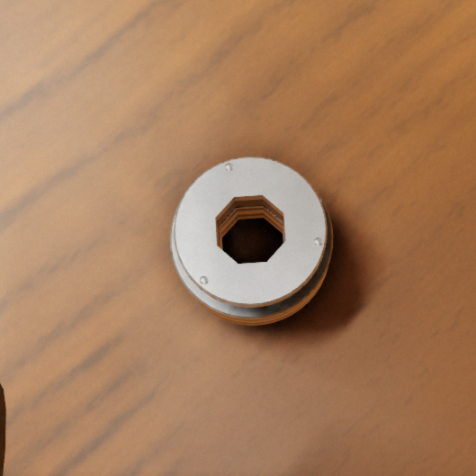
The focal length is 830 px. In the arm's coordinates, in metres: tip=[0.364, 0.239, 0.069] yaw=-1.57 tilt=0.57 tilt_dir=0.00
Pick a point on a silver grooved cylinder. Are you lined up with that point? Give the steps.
Silver grooved cylinder: at (300, 202)
Where the gripper would land: (273, 416)
Error right in the image ≈ 0.005 m
Error up in the image ≈ 0.032 m
Image right, in the arm's axes = (cos(yaw), sin(yaw)) = (cos(-1.57), sin(-1.57)) = (0.001, -1.000)
Image up, in the arm's axes = (-sin(yaw), cos(yaw)) = (1.000, 0.001)
Move = error right * image right + error up * image up = 0.005 * (0.001, -1.000) + 0.032 * (1.000, 0.001) = (0.032, -0.005) m
Target = tip + move = (0.364, 0.239) + (0.032, -0.005) = (0.396, 0.234) m
Distance to move = sqrt(0.032^2 + (-0.005)^2) = 0.032 m
Lined up (within 0.02 m)? 0.032 >= 0.02, so no
